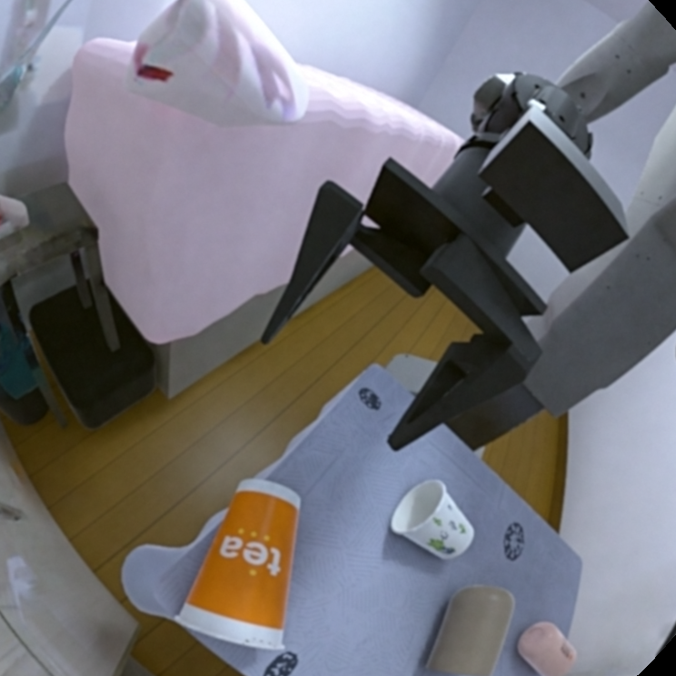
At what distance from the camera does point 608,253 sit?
417 mm

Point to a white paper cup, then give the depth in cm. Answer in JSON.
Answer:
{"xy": [442, 522], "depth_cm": 29.0}

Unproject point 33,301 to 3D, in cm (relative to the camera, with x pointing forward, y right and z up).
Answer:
(81.5, -111.4, 13.2)

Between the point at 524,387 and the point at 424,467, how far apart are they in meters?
0.334

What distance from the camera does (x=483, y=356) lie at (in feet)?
0.490

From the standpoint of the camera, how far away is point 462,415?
2.312 feet

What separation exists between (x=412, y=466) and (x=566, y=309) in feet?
1.232

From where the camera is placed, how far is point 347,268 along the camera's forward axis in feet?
5.588

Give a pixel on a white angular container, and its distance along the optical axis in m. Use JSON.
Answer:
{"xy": [4, 220], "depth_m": 0.313}

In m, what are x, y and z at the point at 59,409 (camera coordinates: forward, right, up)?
(0.707, -0.829, -0.222)

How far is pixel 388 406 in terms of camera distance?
435 mm

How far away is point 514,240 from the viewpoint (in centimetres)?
14.8

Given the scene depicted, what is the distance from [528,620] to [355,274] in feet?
6.094

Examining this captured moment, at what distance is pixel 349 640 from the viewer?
22.5cm

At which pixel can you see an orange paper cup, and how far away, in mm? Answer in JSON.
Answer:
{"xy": [244, 579], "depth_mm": 179}

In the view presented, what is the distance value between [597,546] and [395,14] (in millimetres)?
2845

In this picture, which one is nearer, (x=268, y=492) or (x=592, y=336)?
(x=268, y=492)

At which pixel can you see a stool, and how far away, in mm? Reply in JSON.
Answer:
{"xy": [27, 251], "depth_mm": 378}

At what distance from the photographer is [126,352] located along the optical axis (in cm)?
81.0

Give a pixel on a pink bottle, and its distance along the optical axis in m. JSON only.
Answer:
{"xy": [536, 626], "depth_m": 0.266}

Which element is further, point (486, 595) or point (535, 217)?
point (486, 595)

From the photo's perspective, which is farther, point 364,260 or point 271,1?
point 364,260

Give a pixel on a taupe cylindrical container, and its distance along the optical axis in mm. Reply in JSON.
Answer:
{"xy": [479, 609], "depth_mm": 234}
